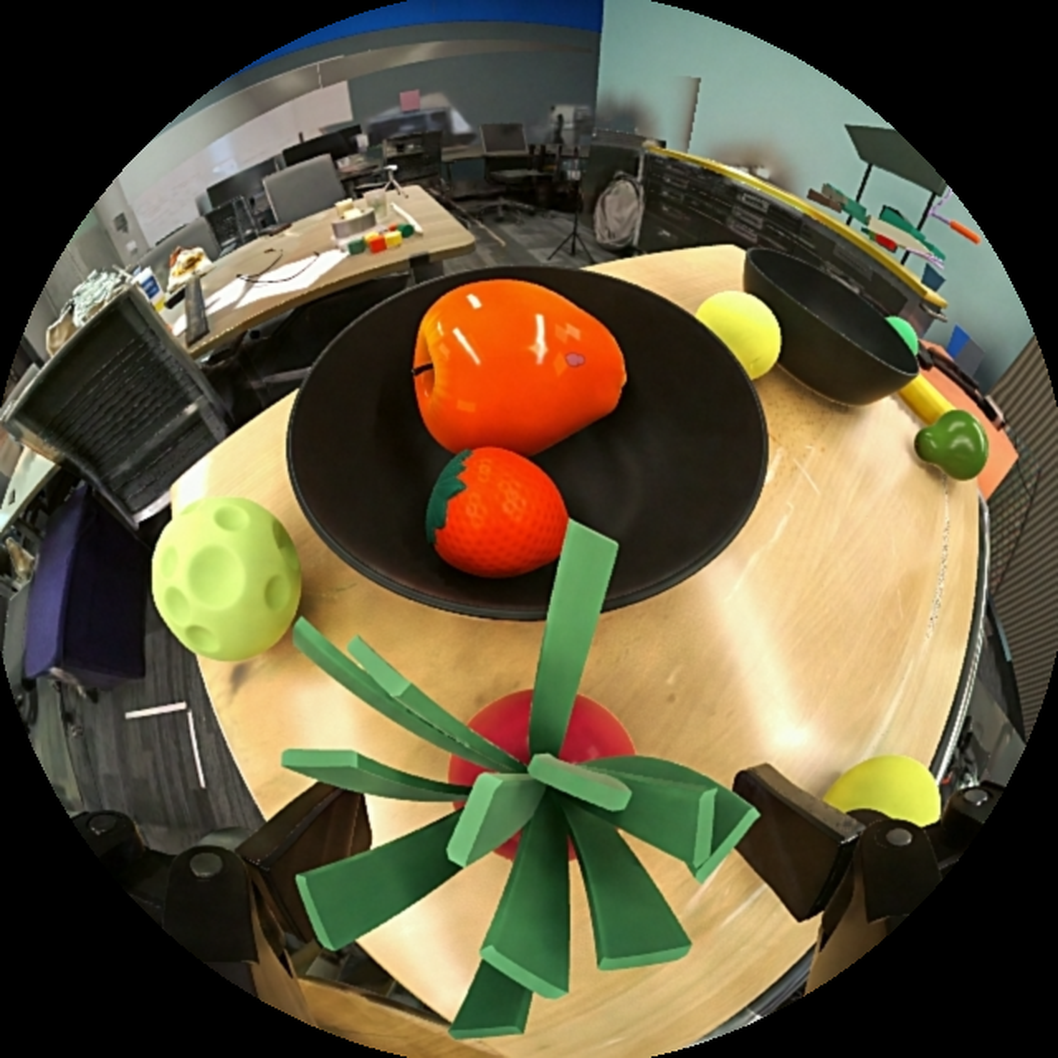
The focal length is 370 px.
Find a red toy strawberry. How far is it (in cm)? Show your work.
Location: (498, 539)
Endpoints: (482, 576), (513, 453)
Apparent size = √((513 - 482)² + (576 - 453)²) = 127 px
Real size ≈ 4.2 cm
Distance from the camera = focal length · real size / apparent size = 370 · 4.2 / 127 = 12.2 cm
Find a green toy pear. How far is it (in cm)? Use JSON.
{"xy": [943, 437], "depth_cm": 16.7}
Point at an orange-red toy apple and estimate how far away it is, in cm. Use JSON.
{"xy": [476, 392], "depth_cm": 11.7}
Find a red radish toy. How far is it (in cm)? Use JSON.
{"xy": [534, 759], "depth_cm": 2.4}
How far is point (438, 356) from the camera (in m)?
0.114
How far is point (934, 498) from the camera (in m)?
0.177
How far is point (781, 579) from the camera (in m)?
0.150
